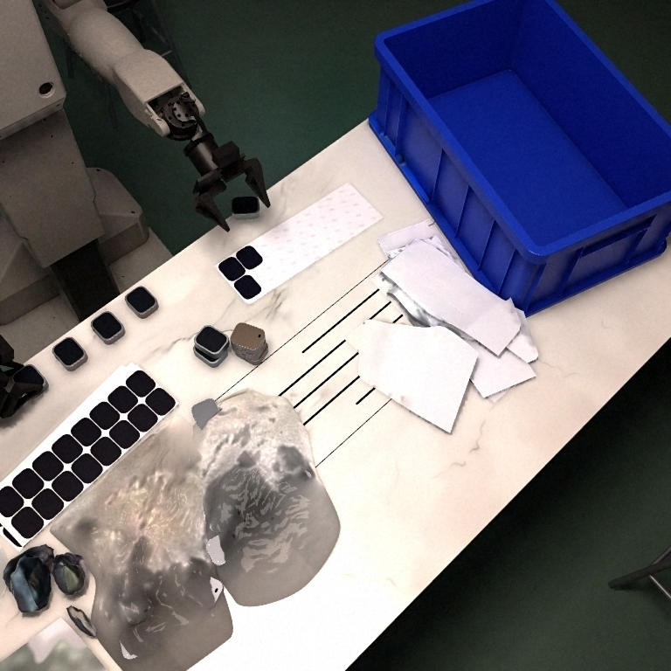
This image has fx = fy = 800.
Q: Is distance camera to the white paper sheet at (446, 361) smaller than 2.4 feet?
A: no
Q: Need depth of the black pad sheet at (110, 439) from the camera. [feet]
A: 4.7 feet
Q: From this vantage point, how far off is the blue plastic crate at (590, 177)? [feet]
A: 5.7 feet
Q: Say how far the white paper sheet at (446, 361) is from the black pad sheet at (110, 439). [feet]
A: 2.0 feet
